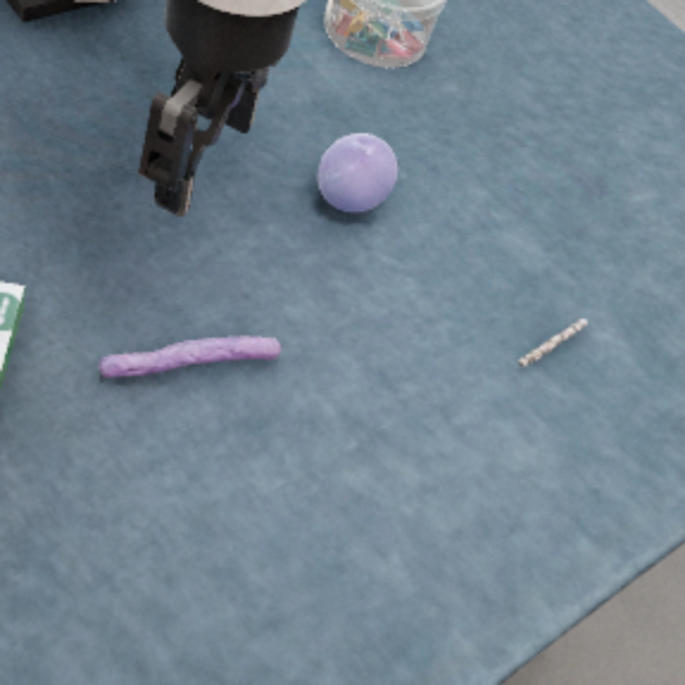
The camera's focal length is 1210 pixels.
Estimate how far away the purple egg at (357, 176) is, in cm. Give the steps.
Real span: about 6.1 cm
Edge pixels: (357, 133), (357, 211)
Apparent span = 211 - 133 = 78 px
Distance = focal length * real span / apparent span = 1210 * 6.1 / 78 = 94.6 cm
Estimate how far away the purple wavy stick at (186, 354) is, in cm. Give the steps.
Real span: about 12.6 cm
Edge pixels: (100, 366), (280, 343)
Apparent span = sqrt((280 - 100)^2 + (366 - 343)^2) = 181 px
Distance = focal length * real span / apparent span = 1210 * 12.6 / 181 = 84.2 cm
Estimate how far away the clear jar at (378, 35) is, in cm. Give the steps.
Real span: about 9.3 cm
Edge pixels: (325, 28), (427, 42)
Apparent span = sqrt((427 - 325)^2 + (42 - 28)^2) = 103 px
Distance = focal length * real span / apparent span = 1210 * 9.3 / 103 = 109.3 cm
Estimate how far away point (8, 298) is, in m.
0.812
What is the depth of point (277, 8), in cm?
65.6
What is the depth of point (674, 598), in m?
1.722
